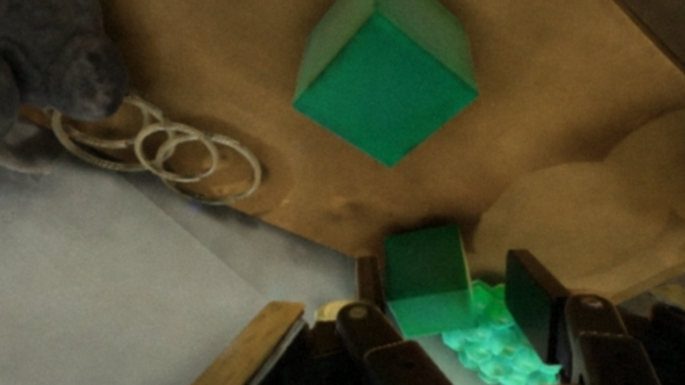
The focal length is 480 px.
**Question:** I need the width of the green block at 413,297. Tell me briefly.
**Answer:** I'd estimate 3.0cm.

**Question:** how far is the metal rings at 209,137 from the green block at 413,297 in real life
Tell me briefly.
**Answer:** It's about 8.6cm.

